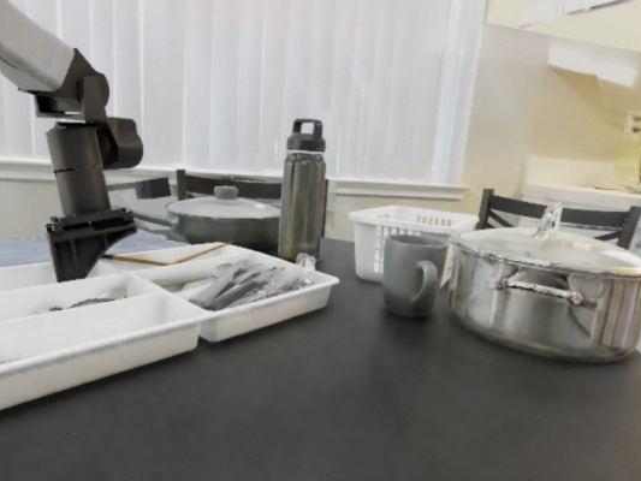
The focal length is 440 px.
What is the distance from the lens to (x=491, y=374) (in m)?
0.48

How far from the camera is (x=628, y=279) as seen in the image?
1.666ft

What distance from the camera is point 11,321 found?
400 mm

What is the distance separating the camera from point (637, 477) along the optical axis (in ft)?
1.10

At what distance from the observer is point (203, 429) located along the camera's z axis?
0.34 meters

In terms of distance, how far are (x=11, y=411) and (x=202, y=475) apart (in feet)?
0.56

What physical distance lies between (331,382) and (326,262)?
18.94 inches

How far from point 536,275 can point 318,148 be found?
1.549 ft

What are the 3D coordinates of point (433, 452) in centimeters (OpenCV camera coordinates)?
(8.6, 16.2, 34.1)

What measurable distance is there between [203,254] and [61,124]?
312 mm

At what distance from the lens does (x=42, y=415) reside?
340 mm

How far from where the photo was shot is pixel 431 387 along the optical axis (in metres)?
0.44

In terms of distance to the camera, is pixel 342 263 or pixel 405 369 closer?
pixel 405 369

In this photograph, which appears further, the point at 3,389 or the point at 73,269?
the point at 73,269

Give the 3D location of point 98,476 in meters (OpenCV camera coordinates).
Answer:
(-0.145, 0.154, 0.284)

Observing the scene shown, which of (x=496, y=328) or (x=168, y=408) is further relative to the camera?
(x=496, y=328)

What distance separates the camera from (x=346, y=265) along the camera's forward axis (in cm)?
89.7

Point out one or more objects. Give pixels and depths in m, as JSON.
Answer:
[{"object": "black chair", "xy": [595, 218], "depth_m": 1.348}, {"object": "large silver pot", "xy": [561, 318], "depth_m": 0.515}, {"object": "dark gray water bottle", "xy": [309, 221], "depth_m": 0.871}, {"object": "gray mug", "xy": [427, 255], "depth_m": 0.598}]
